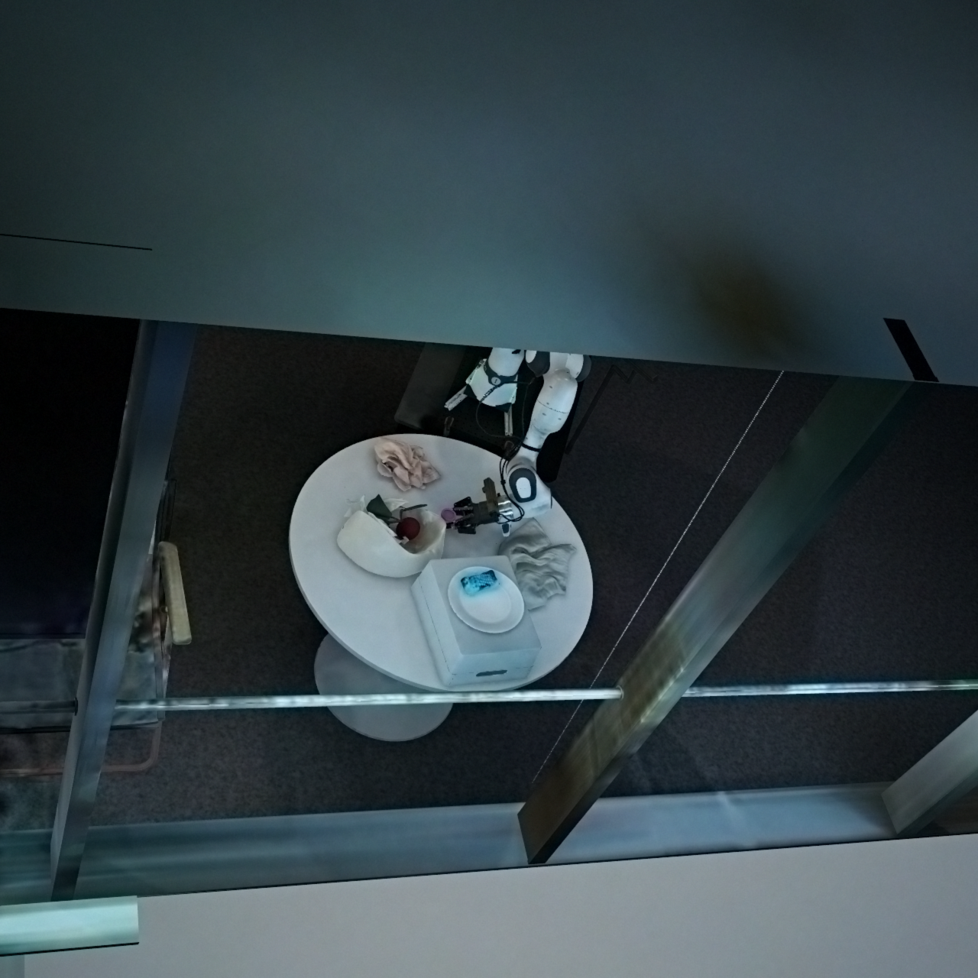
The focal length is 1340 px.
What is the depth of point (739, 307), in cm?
271.6
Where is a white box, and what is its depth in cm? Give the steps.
Position in the image: (457, 666)
Opposite edges: (456, 557), (496, 681)
Apparent span = √((496 − 456)² + (681 − 557)²) = 130 px
True span ≈ 38.9 cm
Distance from the camera = focal length × true span ÷ apparent span = 1340 × 38.9 ÷ 130 = 401.0 cm
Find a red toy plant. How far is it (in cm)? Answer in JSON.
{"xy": [409, 532], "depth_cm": 418.1}
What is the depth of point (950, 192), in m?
3.300
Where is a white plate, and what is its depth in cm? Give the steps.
Position in the image: (500, 601)
Opposite edges: (450, 581), (521, 617)
Apparent span = √((521 − 450)² + (617 − 581)²) = 80 px
True span ≈ 23.8 cm
Distance from the camera = focal length × true span ÷ apparent span = 1340 × 23.8 ÷ 80 = 398.6 cm
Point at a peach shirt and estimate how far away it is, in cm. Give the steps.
Position in the image: (400, 461)
Opposite edges: (386, 437), (418, 487)
Apparent span = √((418 − 386)² + (487 − 437)²) = 59 px
True span ≈ 19.6 cm
Distance from the camera = focal length × true span ÷ apparent span = 1340 × 19.6 ÷ 59 = 445.2 cm
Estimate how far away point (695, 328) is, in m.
2.626
